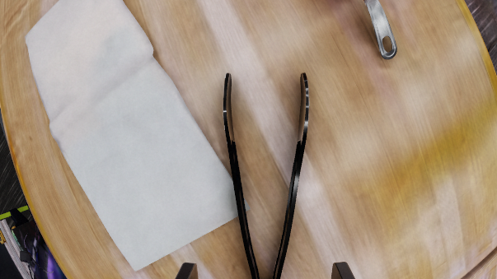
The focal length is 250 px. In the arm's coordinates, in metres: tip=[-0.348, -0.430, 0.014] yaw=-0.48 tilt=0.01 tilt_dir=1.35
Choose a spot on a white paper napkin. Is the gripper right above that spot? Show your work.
White paper napkin: pixel (139, 111)
Where the gripper would land: (264, 212)
Gap right in the picture ≈ -0.110 m
Gap up in the picture ≈ 0.088 m
Picture right, in the arm's axes = (cos(yaw), sin(yaw)) = (cos(-0.48), sin(-0.48)) = (0.887, -0.462)
Picture up, in the arm's axes = (-sin(yaw), cos(yaw)) = (0.462, 0.887)
Move = gap right · picture right + gap up · picture up = -0.110 · (0.887, -0.462) + 0.088 · (0.462, 0.887) = (-0.057, 0.129) m
Target = tip + move = (-0.348, -0.430) + (-0.057, 0.129) = (-0.405, -0.301) m
Distance to move = √((-0.057)² + 0.129²) = 0.141 m
Lined up (within 0.02 m)? 0.141 ≥ 0.02, so no
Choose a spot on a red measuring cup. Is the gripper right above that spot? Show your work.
Red measuring cup: pixel (379, 30)
Where the gripper would land: (264, 212)
Gap right in the picture ≈ 0.099 m
Gap up in the picture ≈ 0.158 m
Picture right, in the arm's axes = (cos(yaw), sin(yaw)) = (cos(-0.48), sin(-0.48)) = (0.887, -0.462)
Picture up, in the arm's axes = (-sin(yaw), cos(yaw)) = (0.462, 0.887)
Move = gap right · picture right + gap up · picture up = 0.099 · (0.887, -0.462) + 0.158 · (0.462, 0.887) = (0.161, 0.094) m
Target = tip + move = (-0.348, -0.430) + (0.161, 0.094) = (-0.187, -0.336) m
Distance to move = √(0.161² + 0.094²) = 0.186 m
Lined up (within 0.02 m)? 0.186 ≥ 0.02, so no
